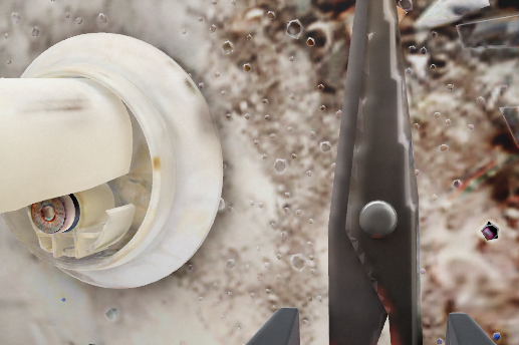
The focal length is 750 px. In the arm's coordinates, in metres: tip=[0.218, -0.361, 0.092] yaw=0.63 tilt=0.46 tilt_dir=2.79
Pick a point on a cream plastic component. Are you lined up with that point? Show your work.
Cream plastic component: at (95, 142)
Going straight down, the gripper lands at: (453, 239)
Error right in the image ≈ -0.085 m
Error up in the image ≈ 0.023 m
Image right, in the arm's axes = (cos(yaw), sin(yaw)) = (cos(0.63), sin(0.63)) = (0.808, 0.589)
Image up, in the arm's axes = (-sin(yaw), cos(yaw)) = (-0.589, 0.808)
Move = error right × image right + error up × image up = -0.085 × (0.808, 0.589) + 0.023 × (-0.589, 0.808) = (-0.082, -0.031) m
Target = tip + move = (0.218, -0.361) + (-0.082, -0.031) = (0.136, -0.392) m
Distance to move = √((-0.082)² + (-0.031)²) = 0.088 m
Lined up (within 0.02 m)? 0.088 ≥ 0.02, so no
